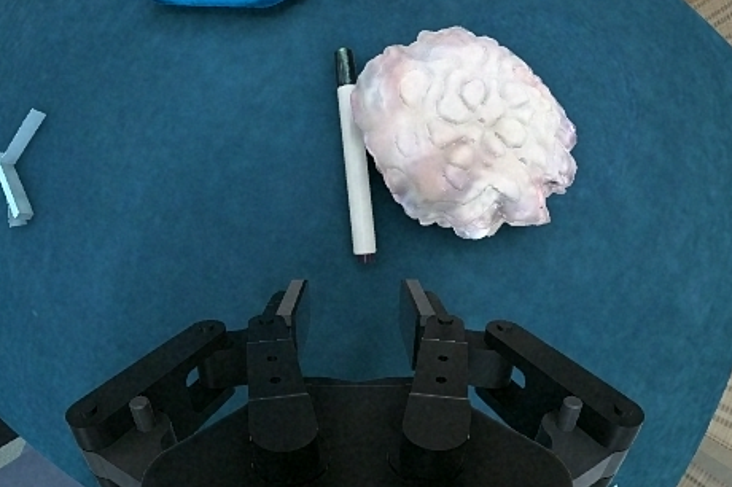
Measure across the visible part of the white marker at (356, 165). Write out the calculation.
Actual span: about 11.4 cm
Edge pixels: (348, 84), (366, 262)
Span in the image = sqrt((366 - 348)^2 + (262 - 84)^2) = 179 px
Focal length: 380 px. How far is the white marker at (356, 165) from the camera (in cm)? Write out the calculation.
Distance from the camera = focal length * actual span / span in the image = 380 * 11.4 / 179 = 24.2 cm
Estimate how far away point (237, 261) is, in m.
0.244
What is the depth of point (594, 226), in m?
0.235
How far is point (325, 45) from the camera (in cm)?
23.8
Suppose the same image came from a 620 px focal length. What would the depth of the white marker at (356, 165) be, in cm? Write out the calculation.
Distance from the camera = focal length * actual span / span in the image = 620 * 11.4 / 179 = 39.5 cm
